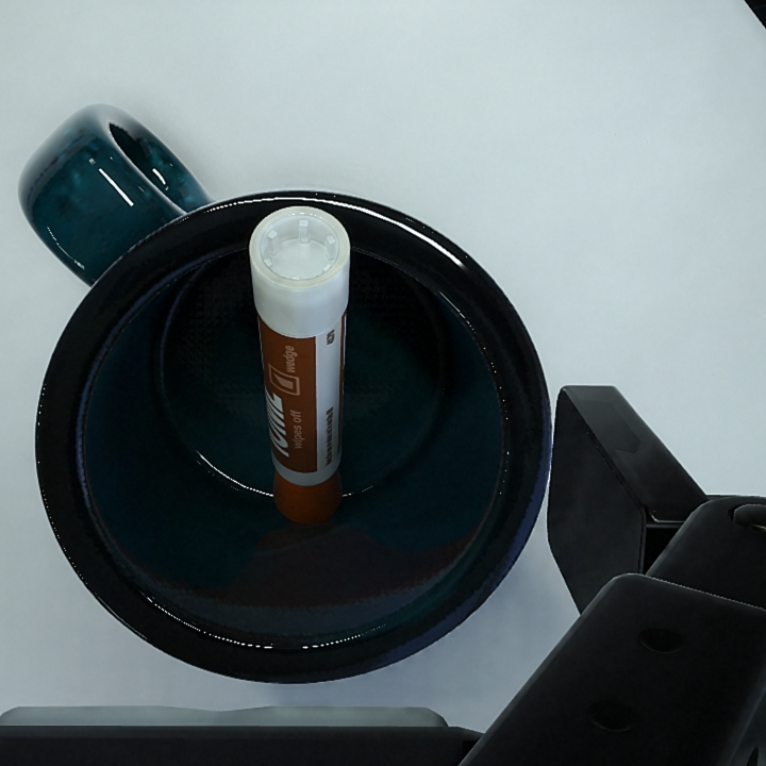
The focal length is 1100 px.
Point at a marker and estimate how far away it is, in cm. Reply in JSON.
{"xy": [307, 398], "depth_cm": 23.0}
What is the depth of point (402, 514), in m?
0.275
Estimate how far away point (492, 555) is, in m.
0.225
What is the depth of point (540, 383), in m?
0.217
